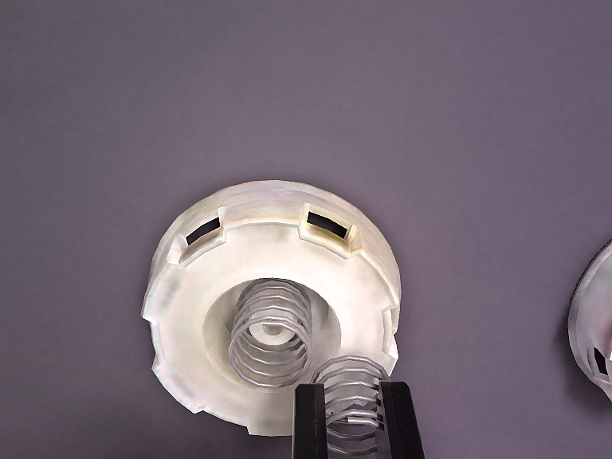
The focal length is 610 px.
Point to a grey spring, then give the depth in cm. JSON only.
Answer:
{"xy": [347, 369], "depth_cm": 13.1}

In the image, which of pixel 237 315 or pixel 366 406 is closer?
pixel 237 315

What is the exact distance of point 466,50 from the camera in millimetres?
133

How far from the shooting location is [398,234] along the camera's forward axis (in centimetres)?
15.2

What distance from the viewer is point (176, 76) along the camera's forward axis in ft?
0.443

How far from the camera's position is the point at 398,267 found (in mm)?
156

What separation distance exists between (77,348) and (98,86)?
0.241 ft

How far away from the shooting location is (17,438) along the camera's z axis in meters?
0.180

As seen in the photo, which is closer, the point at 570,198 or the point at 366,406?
the point at 570,198

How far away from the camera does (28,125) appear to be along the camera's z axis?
14.0 cm

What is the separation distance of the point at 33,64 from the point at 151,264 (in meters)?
0.054

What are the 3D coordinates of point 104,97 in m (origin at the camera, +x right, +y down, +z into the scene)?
(-0.045, -0.030, 0.137)

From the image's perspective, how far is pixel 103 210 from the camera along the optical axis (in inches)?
5.86

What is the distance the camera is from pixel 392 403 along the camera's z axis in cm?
11.9

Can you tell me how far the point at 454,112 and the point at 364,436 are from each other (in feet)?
0.250

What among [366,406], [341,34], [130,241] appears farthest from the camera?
[366,406]

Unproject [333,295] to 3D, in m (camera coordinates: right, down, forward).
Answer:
(0.006, 0.015, 0.138)

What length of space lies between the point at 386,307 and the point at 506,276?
0.038 metres
